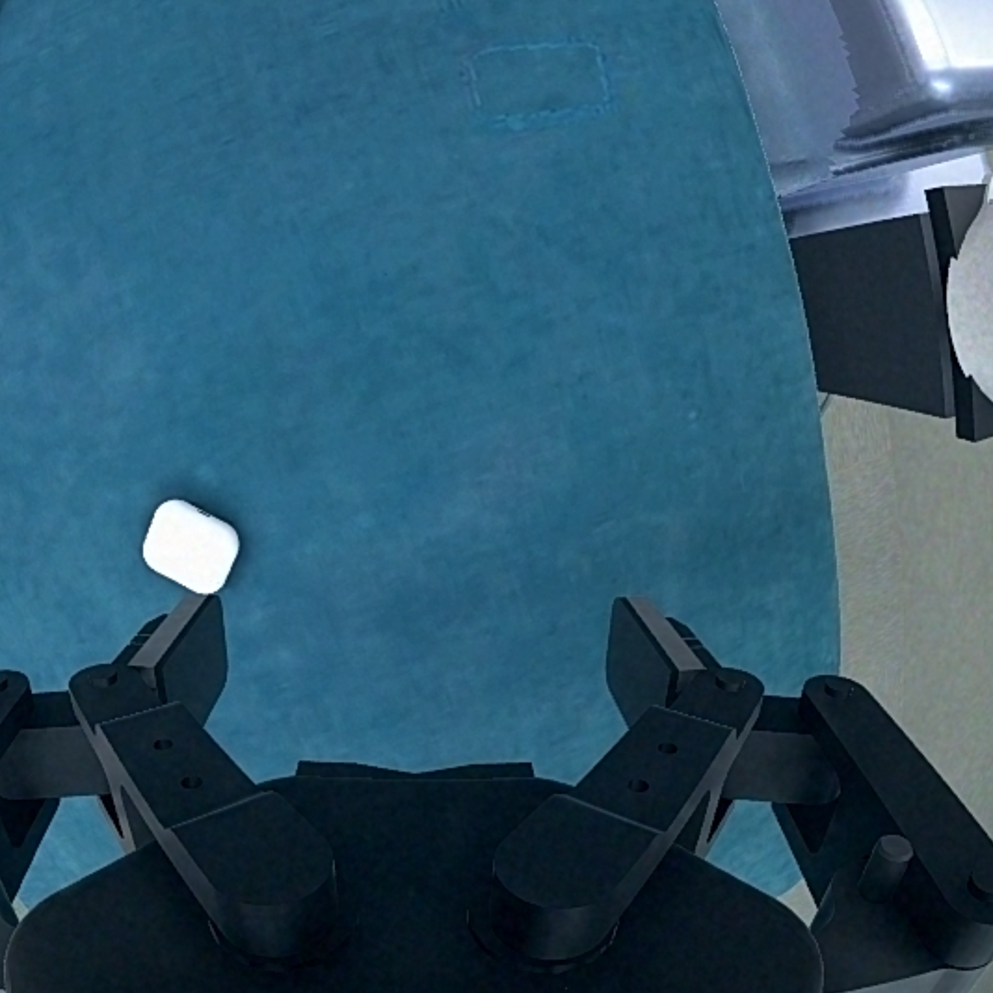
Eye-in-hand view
How far is the spot at 452,538 beyond where the jaws currently end, along the gripper axis? 23.1cm.
Left of the end effector or right of it, where's the spot at 452,538? Right.
does the tool need to go right to center on the spot at 257,172
(Y/N) N.
How far left or right of the fingertips is the spot at 305,302? 6.1cm to the left.
After going 40cm forward, am I still short of the spot at 257,172? (Y/N) N.
According to the camera on the gripper, do we move up or down to point at the spot at 305,302? Up.
i need the depth for the spot at 305,302 36.0cm.
